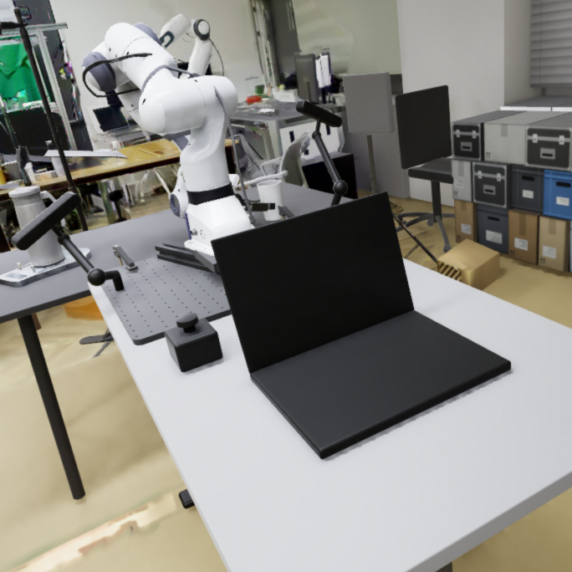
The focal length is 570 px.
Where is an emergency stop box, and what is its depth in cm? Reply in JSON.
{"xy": [191, 341], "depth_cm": 99.5}
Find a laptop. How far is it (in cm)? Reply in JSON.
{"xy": [366, 350], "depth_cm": 96.3}
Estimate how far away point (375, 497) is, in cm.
68.2
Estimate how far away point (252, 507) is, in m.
0.694
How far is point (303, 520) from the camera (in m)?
0.665
